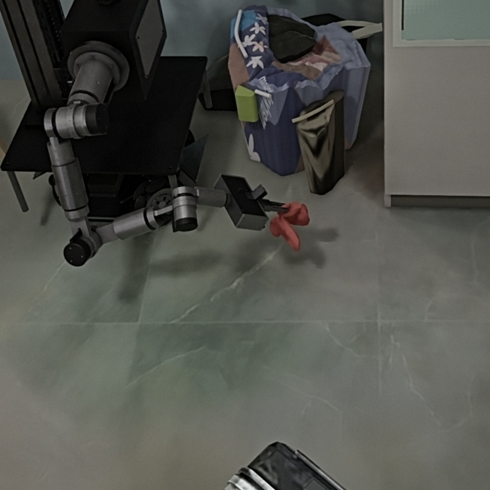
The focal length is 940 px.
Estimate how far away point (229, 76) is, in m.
3.02
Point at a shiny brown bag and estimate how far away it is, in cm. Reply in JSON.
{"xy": [328, 140], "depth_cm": 269.5}
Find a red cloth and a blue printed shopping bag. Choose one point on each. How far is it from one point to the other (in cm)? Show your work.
Red cloth: at (281, 219), depth ~ 245.8 cm
Blue printed shopping bag: at (259, 92), depth ~ 263.1 cm
Gap across the image ~ 34.9 cm
Depth gap = 263.1 - 245.8 = 17.3 cm
Distance = sqrt(gap across the image**2 + depth gap**2) = sqrt(34.9**2 + 17.3**2) = 39.0 cm
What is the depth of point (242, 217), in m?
2.29
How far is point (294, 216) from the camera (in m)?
2.48
